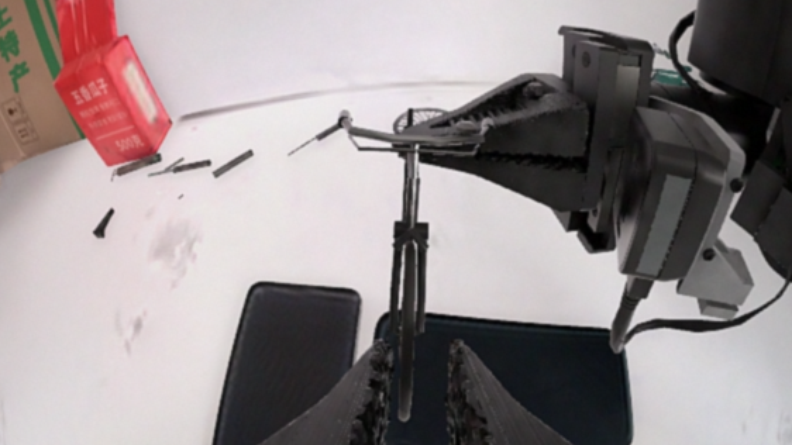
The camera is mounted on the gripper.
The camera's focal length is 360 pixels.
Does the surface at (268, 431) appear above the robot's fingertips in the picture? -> no
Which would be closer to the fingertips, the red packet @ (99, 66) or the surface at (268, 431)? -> surface at (268, 431)
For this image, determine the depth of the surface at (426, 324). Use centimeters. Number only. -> 19.8
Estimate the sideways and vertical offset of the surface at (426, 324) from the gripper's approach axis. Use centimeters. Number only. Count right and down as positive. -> 0.3, 5.7
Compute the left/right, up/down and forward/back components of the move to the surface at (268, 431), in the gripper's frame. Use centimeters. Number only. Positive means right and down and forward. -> -8.0, 8.7, 2.8
